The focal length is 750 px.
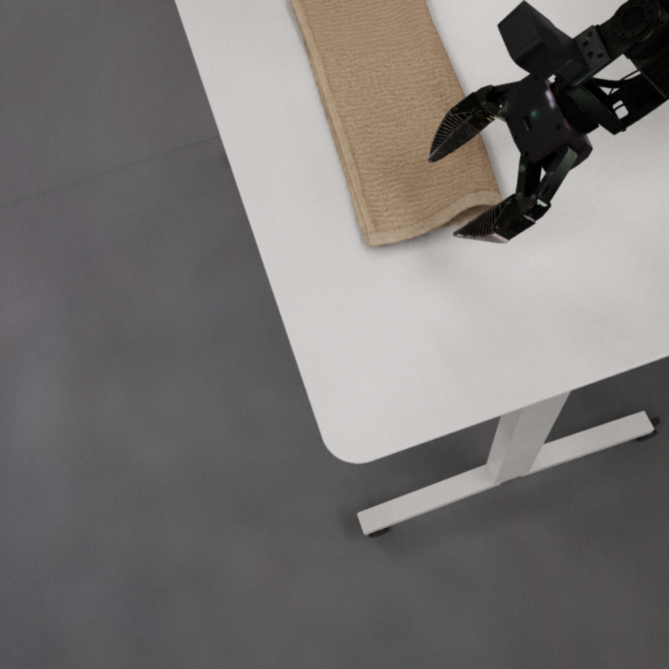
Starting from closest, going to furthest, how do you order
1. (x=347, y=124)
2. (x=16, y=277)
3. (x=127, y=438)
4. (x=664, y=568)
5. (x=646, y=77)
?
(x=646, y=77) → (x=347, y=124) → (x=664, y=568) → (x=127, y=438) → (x=16, y=277)

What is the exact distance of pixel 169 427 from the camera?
64.44 inches

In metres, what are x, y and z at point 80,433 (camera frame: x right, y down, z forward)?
(-0.563, 0.219, 1.655)

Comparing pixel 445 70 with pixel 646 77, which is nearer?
pixel 646 77

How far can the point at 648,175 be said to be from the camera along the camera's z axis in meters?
0.84

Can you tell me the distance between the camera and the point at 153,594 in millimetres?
1495

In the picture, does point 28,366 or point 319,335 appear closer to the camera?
point 319,335

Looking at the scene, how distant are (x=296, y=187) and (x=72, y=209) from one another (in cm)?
120.5

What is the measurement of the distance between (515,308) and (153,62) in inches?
64.48

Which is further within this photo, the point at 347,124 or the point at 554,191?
the point at 347,124

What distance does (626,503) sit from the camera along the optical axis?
146.3 cm

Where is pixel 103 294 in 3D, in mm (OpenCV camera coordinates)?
(-554, -96, 1795)

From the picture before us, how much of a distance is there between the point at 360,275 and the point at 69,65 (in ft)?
5.44

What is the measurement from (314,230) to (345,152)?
0.352ft

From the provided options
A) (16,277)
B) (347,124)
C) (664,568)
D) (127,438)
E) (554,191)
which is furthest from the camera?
(16,277)

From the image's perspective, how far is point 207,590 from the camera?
1486 millimetres

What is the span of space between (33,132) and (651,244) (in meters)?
1.74

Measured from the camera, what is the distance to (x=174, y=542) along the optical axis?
60.35 inches

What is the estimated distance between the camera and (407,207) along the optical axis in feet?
2.78

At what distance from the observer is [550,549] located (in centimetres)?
144.4

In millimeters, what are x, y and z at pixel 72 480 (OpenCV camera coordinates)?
(-564, 315, 1613)

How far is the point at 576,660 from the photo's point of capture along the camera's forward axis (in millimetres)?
1362

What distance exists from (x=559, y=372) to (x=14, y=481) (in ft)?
4.26
